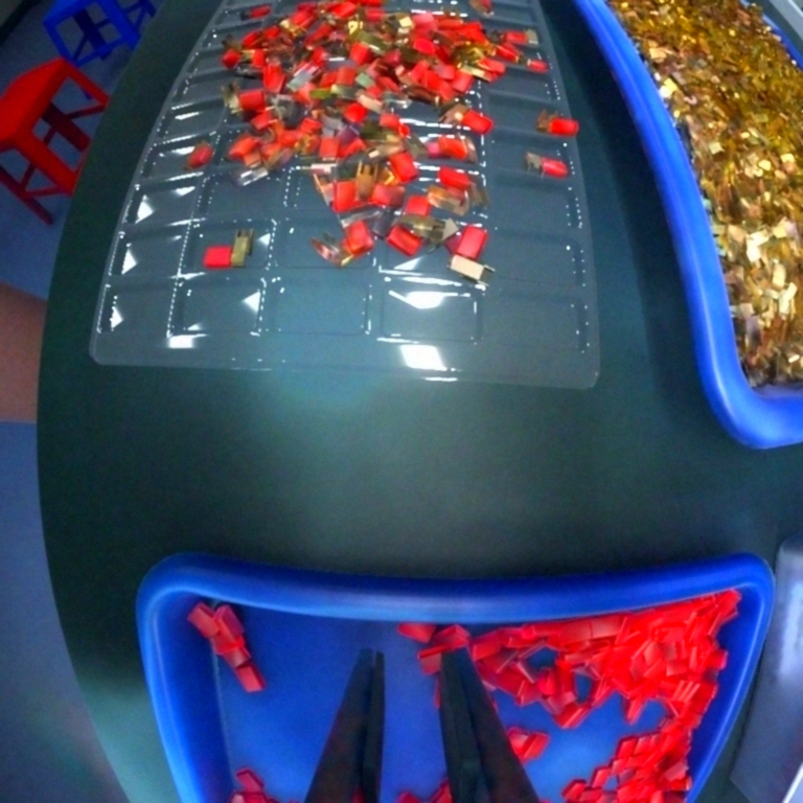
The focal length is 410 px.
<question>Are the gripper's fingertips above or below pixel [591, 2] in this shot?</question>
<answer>Below.</answer>
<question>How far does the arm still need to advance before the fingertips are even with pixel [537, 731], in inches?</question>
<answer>Approx. 1.3 in.</answer>
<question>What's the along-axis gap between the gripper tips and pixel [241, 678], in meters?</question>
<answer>Approx. 0.029 m.</answer>
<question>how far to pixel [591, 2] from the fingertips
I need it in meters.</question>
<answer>Approx. 0.298 m.</answer>
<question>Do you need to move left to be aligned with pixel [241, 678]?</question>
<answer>Yes.</answer>
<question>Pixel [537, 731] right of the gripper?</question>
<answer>Yes.</answer>
